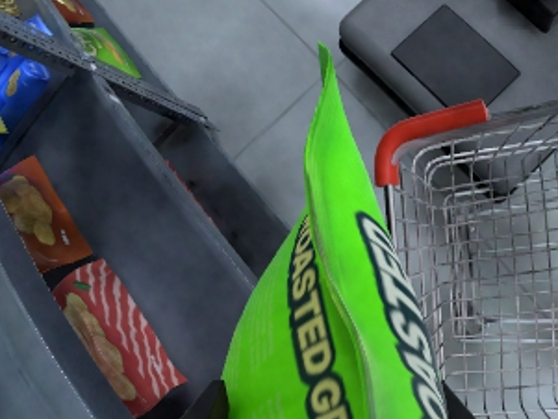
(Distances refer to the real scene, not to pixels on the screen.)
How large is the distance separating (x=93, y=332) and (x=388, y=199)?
433mm

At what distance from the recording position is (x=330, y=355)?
4.22 inches

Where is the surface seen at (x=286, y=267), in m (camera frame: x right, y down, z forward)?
(0.002, 0.016, 0.136)

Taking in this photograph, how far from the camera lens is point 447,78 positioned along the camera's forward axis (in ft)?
2.77

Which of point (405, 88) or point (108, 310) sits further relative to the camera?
point (405, 88)

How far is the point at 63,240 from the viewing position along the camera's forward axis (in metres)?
0.69

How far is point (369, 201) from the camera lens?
0.437 feet

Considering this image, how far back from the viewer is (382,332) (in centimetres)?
10.1

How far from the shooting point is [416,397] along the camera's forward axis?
9.0 centimetres

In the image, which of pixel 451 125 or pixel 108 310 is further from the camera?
pixel 108 310

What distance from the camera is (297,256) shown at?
13.3 cm

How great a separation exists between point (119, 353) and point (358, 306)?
0.57 metres

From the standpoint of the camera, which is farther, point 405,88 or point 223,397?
point 405,88

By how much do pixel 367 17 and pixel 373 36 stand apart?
0.04 metres

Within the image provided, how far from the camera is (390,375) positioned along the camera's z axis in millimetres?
89

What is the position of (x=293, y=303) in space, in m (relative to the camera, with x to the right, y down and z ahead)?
(0.004, 0.024, 0.124)

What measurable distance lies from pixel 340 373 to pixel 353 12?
0.93 metres
